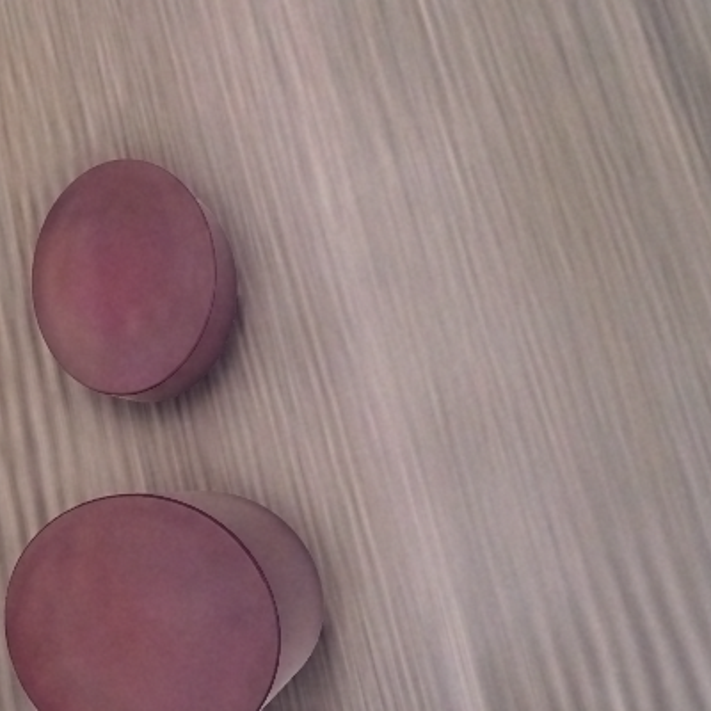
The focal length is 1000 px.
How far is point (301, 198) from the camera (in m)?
0.182
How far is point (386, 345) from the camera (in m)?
0.175
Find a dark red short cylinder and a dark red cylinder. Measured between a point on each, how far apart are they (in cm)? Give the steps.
Dark red short cylinder: at (146, 327), depth ~ 16.9 cm
Dark red cylinder: at (135, 591), depth ~ 14.0 cm
Gap across the image ~ 3.8 cm
Depth gap = 16.9 - 14.0 = 2.9 cm
Total distance = sqrt(gap across the image**2 + depth gap**2) = sqrt(3.8**2 + 2.9**2) = 4.8 cm
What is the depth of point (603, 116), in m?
0.170
